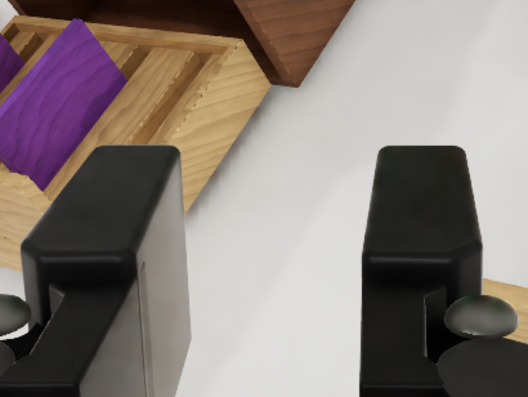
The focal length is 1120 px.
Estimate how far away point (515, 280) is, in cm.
28.4
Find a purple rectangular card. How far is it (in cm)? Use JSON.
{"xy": [25, 129], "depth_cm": 33.2}
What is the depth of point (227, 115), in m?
0.346
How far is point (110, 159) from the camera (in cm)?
8.8
